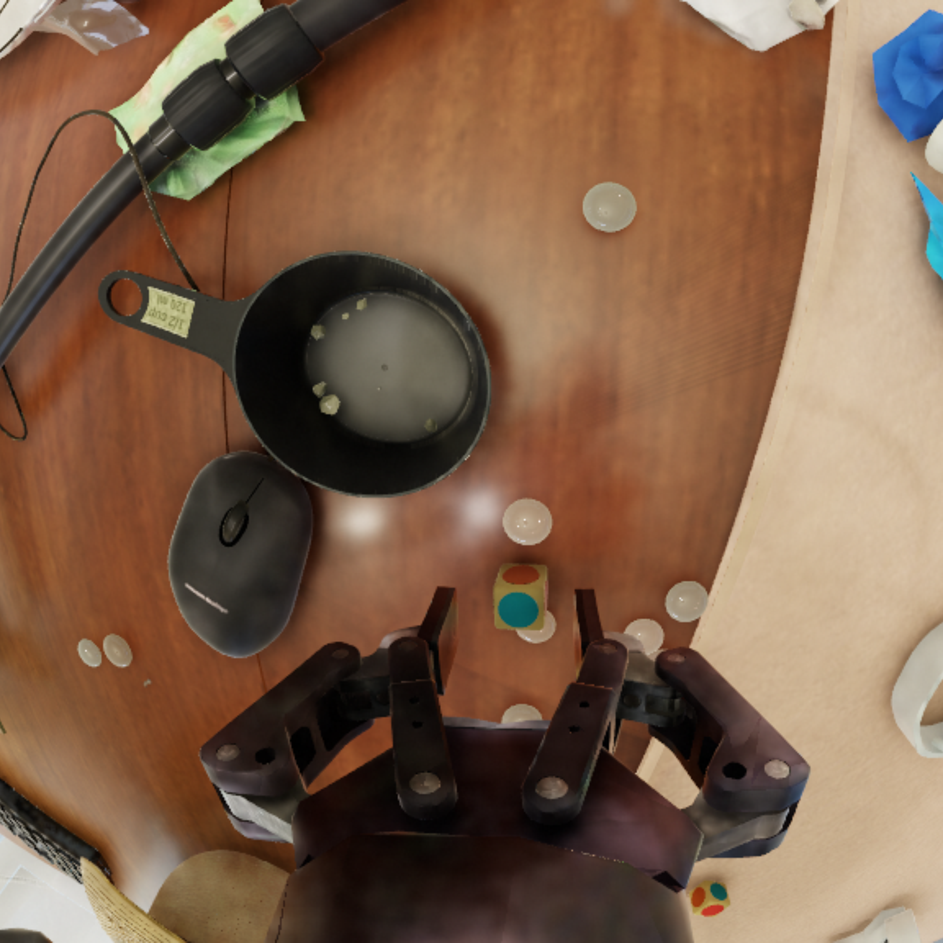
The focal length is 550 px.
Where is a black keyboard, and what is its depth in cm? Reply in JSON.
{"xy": [64, 853], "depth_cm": 29.8}
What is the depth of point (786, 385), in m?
0.208
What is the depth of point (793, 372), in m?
0.206
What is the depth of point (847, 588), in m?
0.233
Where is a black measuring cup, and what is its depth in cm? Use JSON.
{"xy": [392, 401], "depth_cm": 20.9}
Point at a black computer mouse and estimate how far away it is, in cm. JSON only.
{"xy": [230, 509], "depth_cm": 19.6}
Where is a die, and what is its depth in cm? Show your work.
Position in the image: (526, 590)
Edges: (492, 596), (546, 596)
Span in the image = 546 - 492 = 54 px
True span ≈ 2.1 cm
Distance from the camera = focal length × true span / span in the image = 550 × 2.1 / 54 = 21.4 cm
